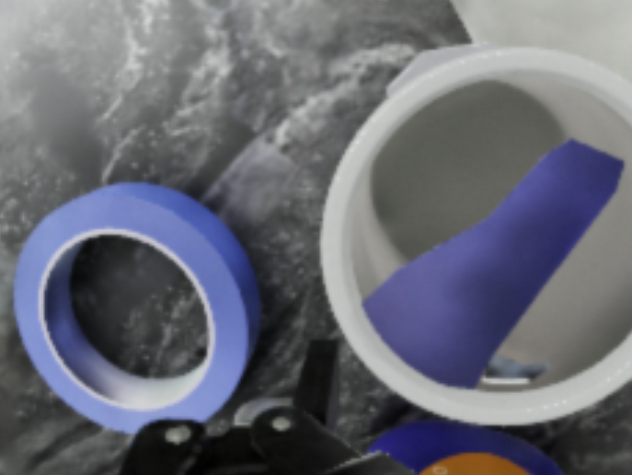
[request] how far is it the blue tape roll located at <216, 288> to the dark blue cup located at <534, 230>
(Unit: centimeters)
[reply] 13.2 cm
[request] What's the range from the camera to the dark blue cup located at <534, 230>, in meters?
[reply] 0.141 m
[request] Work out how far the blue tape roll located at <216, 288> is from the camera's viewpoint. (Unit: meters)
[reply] 0.237 m
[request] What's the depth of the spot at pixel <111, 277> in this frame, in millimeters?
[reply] 270 mm
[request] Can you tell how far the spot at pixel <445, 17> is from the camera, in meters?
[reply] 0.224 m
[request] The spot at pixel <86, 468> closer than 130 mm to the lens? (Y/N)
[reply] N
